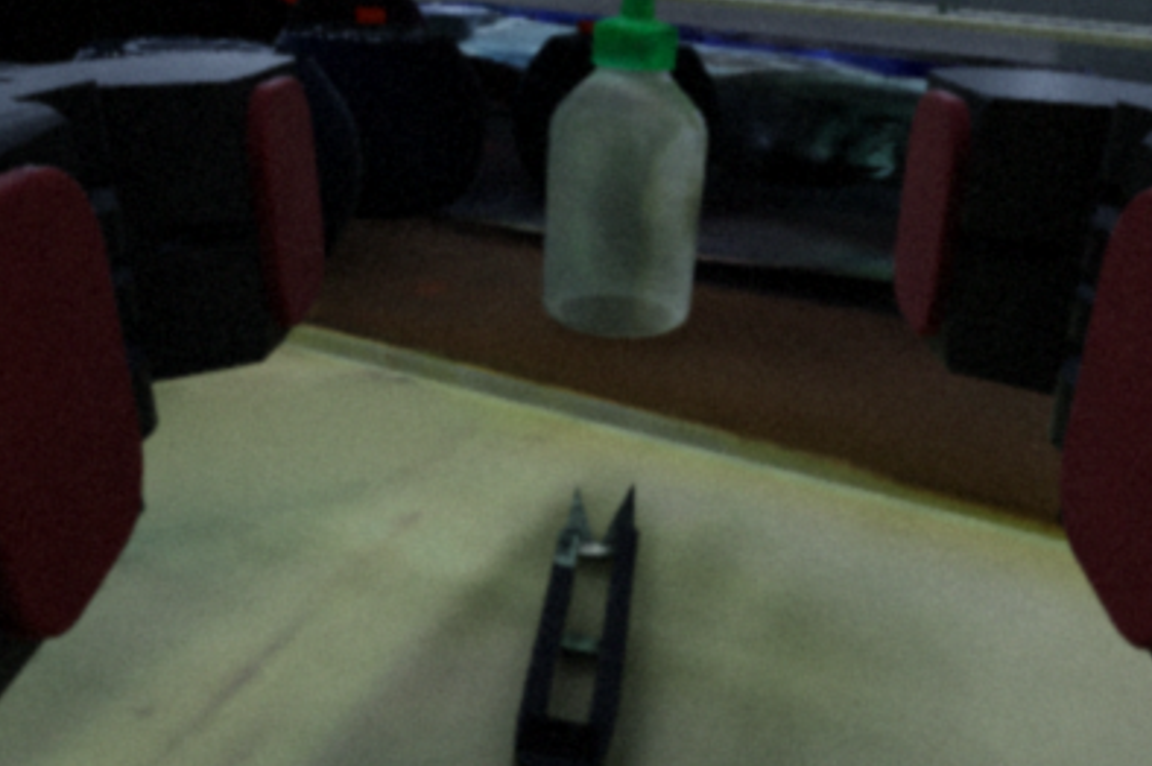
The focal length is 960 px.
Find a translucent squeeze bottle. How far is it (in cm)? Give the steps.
Pixel: (618, 252)
Opposite edges: (613, 335), (633, 70)
Apparent size = sqrt((633 - 613)**2 + (335 - 70)**2) = 266 px
True size ~ 10.5 cm
Depth = focal length * true size / apparent size = 960 * 10.5 / 266 = 37.9 cm
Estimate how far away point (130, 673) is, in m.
0.223
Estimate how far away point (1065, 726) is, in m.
0.230
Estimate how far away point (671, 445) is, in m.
0.346
